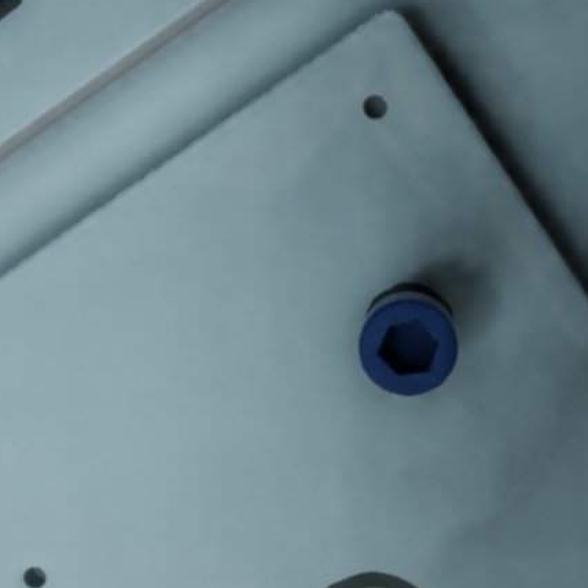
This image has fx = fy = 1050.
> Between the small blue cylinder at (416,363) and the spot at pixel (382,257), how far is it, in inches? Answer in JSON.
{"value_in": 0.8}
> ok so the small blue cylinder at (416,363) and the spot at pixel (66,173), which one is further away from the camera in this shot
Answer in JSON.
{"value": "spot at pixel (66,173)"}
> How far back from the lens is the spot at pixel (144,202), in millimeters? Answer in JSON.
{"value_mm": 155}
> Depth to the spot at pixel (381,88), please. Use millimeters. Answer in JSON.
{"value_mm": 149}
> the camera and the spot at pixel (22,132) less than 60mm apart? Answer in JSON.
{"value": false}
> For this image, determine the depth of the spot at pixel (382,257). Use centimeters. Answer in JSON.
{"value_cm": 15.2}
